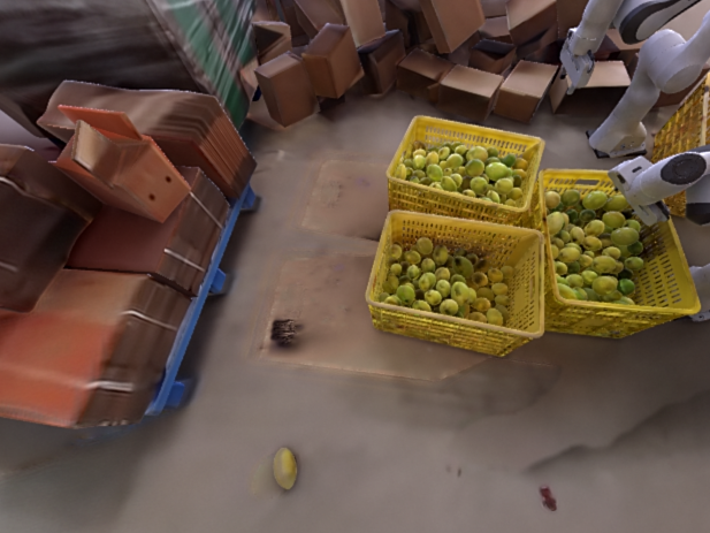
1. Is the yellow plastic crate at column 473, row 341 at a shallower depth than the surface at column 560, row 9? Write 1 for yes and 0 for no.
1
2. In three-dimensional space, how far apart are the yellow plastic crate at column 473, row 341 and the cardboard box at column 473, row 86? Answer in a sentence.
I get 124.5 cm.
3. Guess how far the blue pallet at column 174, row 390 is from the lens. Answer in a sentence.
That's 98.5 cm.
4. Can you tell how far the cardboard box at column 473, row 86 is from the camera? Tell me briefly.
Maybe 147.3 cm.
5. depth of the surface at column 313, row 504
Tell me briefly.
81.5 cm from the camera.
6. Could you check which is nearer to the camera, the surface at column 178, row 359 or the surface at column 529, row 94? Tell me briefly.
the surface at column 178, row 359
